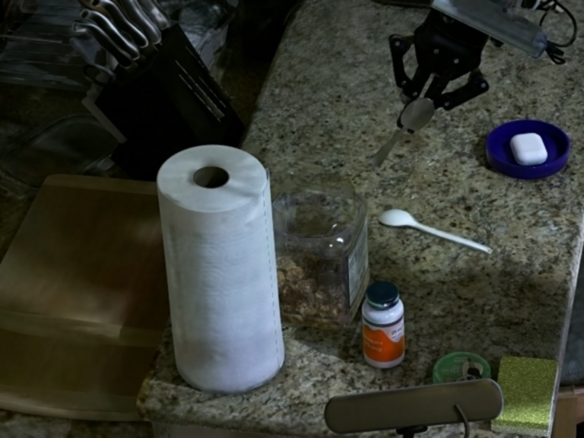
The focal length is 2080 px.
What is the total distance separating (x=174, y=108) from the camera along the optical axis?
298.5cm

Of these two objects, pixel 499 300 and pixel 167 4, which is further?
pixel 167 4

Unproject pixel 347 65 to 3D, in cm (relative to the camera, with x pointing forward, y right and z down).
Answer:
(312.1, 8.4, -23.1)

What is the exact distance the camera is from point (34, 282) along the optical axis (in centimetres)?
289.3

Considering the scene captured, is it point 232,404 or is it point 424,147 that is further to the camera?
point 424,147

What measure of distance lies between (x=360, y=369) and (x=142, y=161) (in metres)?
0.633

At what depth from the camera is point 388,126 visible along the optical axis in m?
2.988

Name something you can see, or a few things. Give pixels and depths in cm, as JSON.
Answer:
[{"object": "yellow sponge", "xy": [527, 401], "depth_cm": 248.4}, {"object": "metal spoon", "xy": [425, 106], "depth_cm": 238.9}, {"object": "white plastic spoon", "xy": [404, 217], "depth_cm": 279.6}, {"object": "knife", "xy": [134, 12], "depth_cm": 296.0}, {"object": "white paper towel roll", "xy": [225, 192], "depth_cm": 241.1}]

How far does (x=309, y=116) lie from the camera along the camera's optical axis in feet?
9.901

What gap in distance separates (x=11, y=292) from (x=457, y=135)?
2.183 feet

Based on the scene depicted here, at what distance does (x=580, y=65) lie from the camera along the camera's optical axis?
121.66 inches

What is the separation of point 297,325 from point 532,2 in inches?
20.61

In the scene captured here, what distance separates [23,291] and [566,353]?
2.683ft

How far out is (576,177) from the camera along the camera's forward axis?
2.870m

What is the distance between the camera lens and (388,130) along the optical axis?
2981 millimetres

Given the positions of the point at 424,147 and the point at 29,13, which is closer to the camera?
the point at 424,147

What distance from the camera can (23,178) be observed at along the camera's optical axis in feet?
10.221

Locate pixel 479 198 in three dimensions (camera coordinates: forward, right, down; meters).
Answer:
(2.842, 0.256, -0.027)
